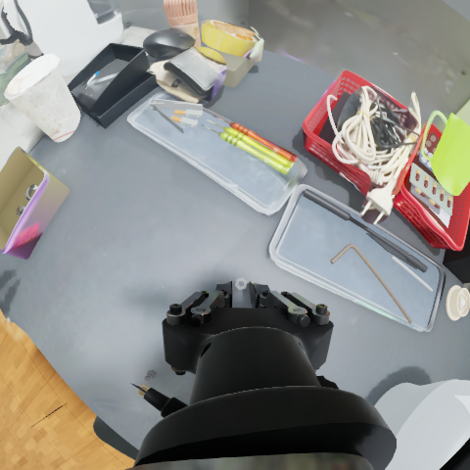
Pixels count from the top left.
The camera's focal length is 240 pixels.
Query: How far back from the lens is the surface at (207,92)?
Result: 11.0 inches.
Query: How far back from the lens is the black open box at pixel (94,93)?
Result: 11.4 inches.
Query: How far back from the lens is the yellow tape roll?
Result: 10.4 inches.
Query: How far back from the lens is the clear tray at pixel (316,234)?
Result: 9.7 inches.
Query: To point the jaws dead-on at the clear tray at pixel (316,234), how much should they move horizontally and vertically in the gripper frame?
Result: 3.3 inches to the right, 1.9 inches up.
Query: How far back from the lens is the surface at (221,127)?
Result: 11.0 inches.
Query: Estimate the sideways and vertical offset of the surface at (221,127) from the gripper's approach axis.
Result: 0.8 inches to the left, 7.1 inches up.
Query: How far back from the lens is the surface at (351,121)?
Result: 8.9 inches.
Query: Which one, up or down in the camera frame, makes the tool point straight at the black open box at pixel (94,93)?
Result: Up.
